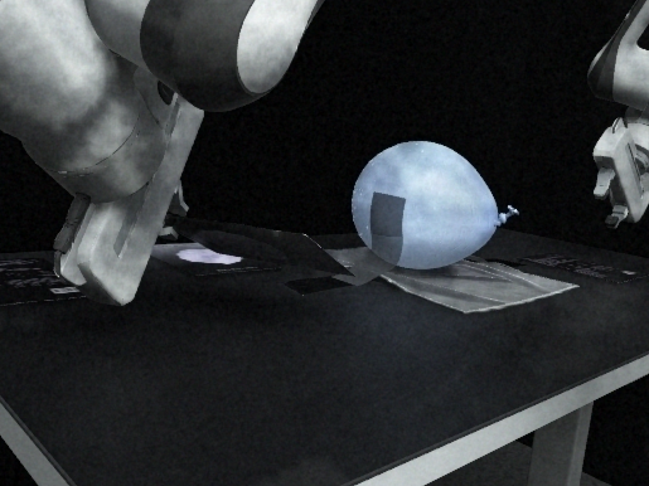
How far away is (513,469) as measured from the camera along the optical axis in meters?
2.055

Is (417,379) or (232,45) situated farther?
(417,379)

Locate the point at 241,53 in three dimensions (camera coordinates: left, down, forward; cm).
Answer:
(4.7, -10.7, 35.4)

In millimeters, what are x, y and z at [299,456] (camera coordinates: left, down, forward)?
(15, 124, 374)

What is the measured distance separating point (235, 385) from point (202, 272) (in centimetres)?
32.0

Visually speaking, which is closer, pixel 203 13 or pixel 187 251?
pixel 203 13

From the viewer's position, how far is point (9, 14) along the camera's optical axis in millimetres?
329

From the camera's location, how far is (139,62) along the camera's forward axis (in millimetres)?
392

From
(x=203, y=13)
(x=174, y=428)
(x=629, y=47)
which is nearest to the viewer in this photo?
(x=203, y=13)

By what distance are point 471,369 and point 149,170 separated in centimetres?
31.1

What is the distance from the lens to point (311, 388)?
472 millimetres

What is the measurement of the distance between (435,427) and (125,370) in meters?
0.225

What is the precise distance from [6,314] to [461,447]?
1.320 ft

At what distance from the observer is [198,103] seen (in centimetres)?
38.3

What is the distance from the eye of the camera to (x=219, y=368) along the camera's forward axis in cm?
49.2

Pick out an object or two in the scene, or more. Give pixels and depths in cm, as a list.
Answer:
- blue balloon [441, 204]: 80.9 cm
- grey towel [473, 296]: 77.5 cm
- face mask packet [592, 267]: 106.1 cm

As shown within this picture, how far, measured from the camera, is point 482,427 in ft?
1.447

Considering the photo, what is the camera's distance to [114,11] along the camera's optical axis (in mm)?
373
